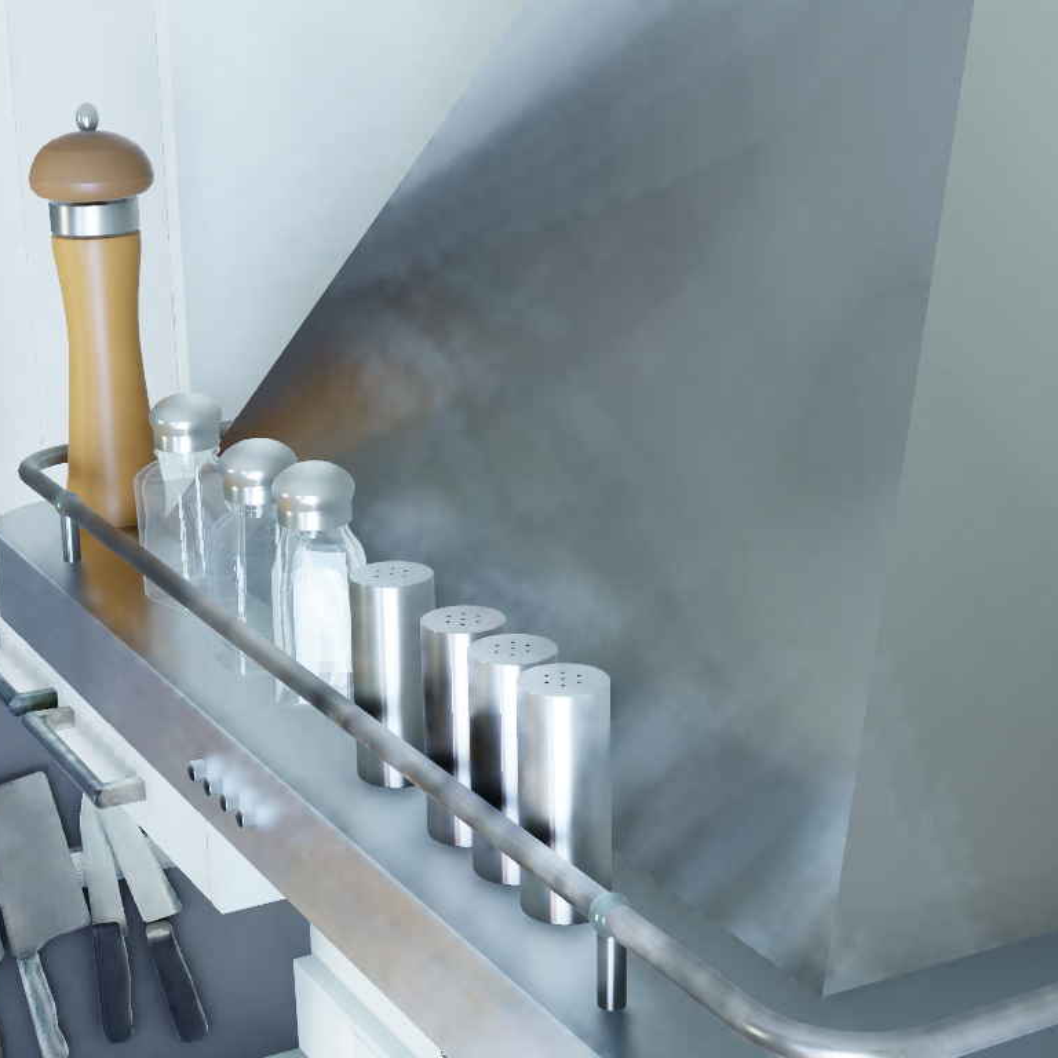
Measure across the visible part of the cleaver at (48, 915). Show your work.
Actual size ≈ 7.9 cm
Opposite edges: (5, 928), (86, 904)
Size in the image = √((86 − 5)² + (928 − 904)²) = 84 px
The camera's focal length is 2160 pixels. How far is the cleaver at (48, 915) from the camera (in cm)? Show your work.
Depth = focal length × actual size ÷ size in the image = 2160 × 7.9 ÷ 84 = 203.1 cm
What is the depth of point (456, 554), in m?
0.911
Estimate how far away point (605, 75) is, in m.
0.951
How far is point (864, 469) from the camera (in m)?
0.727
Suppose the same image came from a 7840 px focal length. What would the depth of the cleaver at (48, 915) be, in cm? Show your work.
Depth = focal length × actual size ÷ size in the image = 7840 × 7.9 ÷ 84 = 737.3 cm
